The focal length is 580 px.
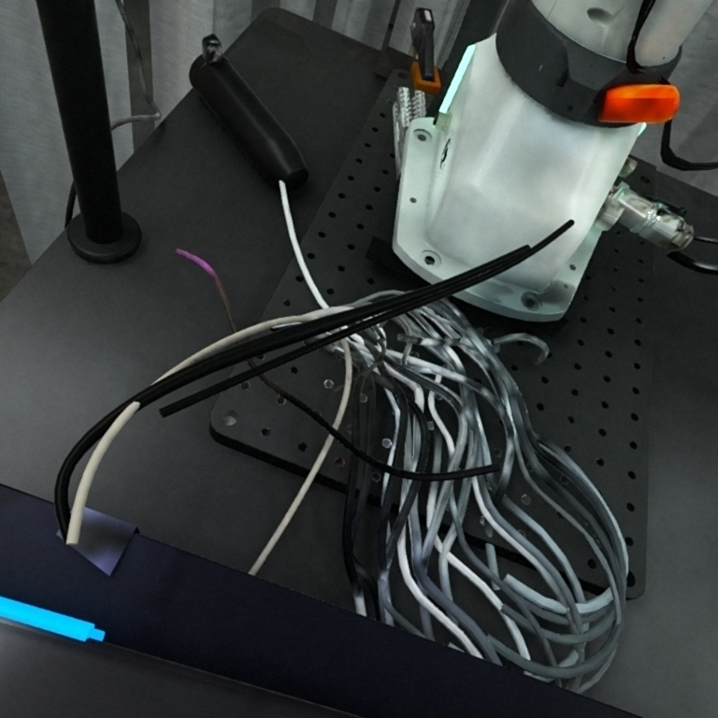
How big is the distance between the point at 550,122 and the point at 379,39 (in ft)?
2.587

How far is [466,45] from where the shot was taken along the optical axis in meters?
1.128

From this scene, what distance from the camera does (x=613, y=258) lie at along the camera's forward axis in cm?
53.7

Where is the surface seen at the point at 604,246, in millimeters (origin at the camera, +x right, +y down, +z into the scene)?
(231, -106, 542)

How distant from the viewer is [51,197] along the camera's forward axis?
1.250m

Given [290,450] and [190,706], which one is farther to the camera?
[290,450]

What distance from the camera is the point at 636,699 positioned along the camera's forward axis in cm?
35.5

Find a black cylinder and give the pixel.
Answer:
(263,142)

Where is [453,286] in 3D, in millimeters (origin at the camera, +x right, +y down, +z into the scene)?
(47, -36, 282)

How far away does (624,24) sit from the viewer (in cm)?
33.5

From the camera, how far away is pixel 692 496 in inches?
17.39

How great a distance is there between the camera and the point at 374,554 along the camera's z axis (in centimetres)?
36.2

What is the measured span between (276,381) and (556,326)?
0.217 metres

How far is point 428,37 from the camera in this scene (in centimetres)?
60.0

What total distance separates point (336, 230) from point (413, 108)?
0.172m

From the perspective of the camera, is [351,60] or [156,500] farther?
[351,60]

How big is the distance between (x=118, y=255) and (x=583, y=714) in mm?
395

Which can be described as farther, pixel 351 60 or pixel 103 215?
pixel 351 60
